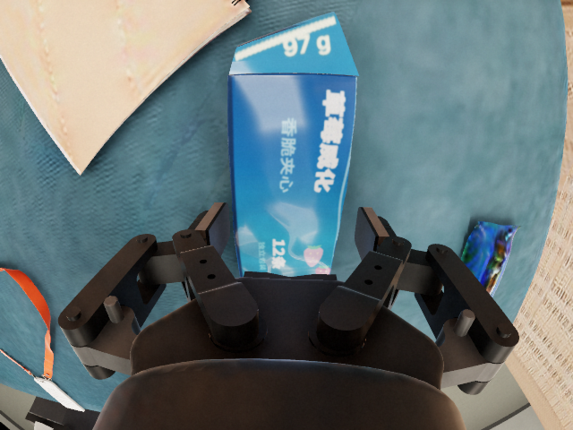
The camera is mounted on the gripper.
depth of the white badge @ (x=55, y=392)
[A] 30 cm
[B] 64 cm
[A]

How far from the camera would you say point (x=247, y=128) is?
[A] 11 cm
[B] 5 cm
[A]

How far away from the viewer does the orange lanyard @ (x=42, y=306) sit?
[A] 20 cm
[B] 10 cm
[A]

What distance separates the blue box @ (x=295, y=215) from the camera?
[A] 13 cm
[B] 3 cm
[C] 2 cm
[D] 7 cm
[A]

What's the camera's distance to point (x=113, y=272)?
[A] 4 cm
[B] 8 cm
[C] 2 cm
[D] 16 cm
[B]

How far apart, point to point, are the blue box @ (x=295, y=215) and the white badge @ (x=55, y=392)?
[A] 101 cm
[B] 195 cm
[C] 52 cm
[C]

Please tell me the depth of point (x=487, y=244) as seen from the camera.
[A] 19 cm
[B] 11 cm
[A]

